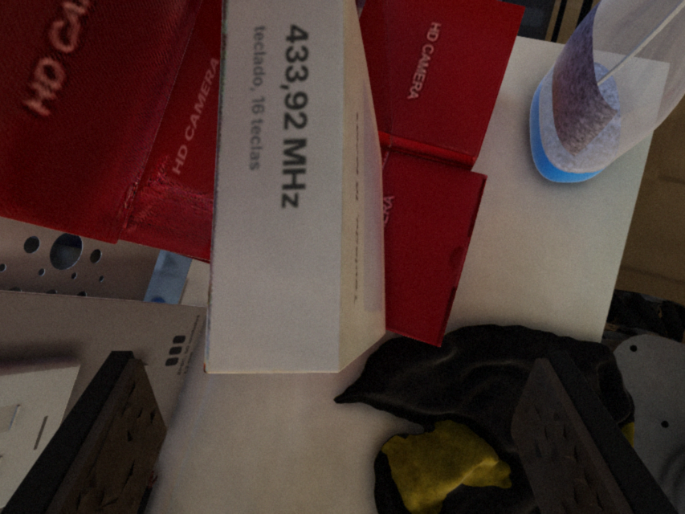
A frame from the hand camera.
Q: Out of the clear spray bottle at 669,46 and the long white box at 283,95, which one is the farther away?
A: the clear spray bottle
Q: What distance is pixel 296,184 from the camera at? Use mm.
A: about 117mm
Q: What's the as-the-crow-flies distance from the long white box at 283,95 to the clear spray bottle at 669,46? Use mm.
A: about 214mm
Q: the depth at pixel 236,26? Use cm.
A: about 12.4cm
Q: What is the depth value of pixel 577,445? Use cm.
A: about 7.2cm
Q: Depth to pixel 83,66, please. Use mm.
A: about 110mm
